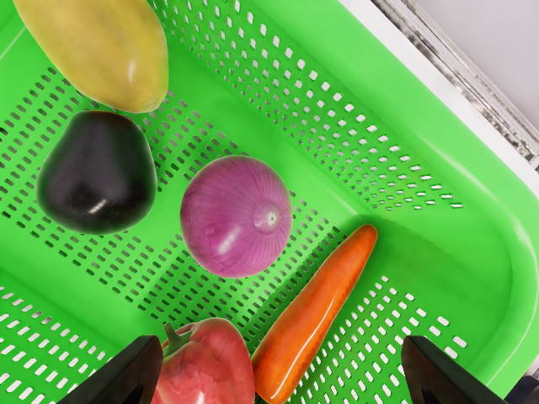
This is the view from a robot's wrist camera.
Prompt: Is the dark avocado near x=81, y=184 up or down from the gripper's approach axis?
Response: Shift up.

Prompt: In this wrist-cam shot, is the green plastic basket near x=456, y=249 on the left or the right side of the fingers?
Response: Right, that's it.

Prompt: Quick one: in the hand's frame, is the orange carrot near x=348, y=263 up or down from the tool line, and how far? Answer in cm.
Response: Go 2.4 centimetres down.

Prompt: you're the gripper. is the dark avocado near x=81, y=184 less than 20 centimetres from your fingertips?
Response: Yes

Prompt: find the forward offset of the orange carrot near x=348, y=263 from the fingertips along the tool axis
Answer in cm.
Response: 8.4 centimetres along the approach axis.

